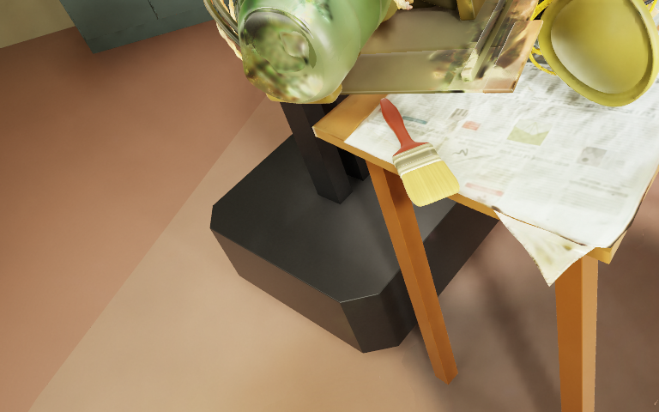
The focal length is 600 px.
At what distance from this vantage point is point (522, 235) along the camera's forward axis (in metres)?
0.654

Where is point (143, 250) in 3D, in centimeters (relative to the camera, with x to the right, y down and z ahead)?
(-61.9, 14.7, 200.6)

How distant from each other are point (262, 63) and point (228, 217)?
1.091 metres

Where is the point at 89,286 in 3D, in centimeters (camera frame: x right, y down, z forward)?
(-77.9, 26.1, 195.6)

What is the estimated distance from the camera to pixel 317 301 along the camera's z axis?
1.413m

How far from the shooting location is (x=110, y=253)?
2.044m

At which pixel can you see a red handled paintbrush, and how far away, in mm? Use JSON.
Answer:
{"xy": [423, 175], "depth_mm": 729}

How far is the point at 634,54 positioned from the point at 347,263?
857 mm

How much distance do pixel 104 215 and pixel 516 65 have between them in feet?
6.406

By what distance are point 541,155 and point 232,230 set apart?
3.287ft

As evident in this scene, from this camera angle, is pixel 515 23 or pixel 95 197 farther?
pixel 95 197

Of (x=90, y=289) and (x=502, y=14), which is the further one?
(x=90, y=289)

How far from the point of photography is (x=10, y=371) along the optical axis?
1788mm

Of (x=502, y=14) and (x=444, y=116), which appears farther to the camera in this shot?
(x=444, y=116)

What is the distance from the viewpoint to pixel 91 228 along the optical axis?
85.63 inches

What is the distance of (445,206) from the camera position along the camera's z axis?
1418 mm

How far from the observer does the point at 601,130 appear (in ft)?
2.356

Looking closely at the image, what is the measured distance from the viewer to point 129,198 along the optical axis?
2240 mm
